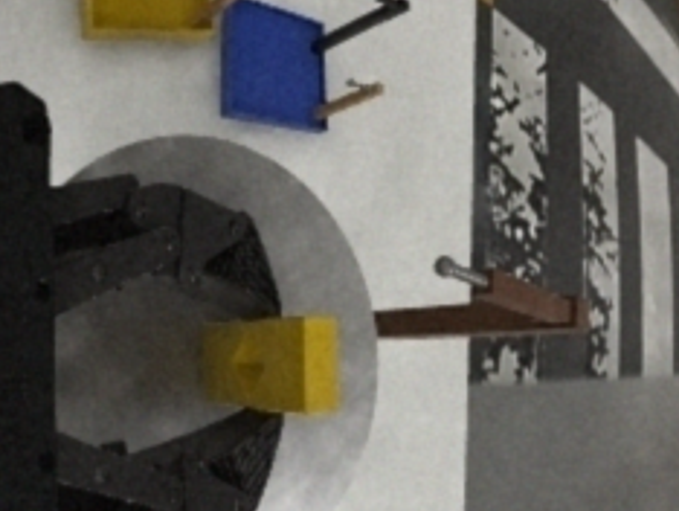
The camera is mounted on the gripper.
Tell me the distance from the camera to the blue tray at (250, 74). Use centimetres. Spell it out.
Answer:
fifty-one centimetres
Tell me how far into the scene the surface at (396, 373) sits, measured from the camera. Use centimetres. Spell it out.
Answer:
sixty centimetres
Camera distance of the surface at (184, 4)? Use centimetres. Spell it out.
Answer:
forty-six centimetres
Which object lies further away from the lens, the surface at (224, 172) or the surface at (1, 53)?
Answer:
the surface at (1, 53)
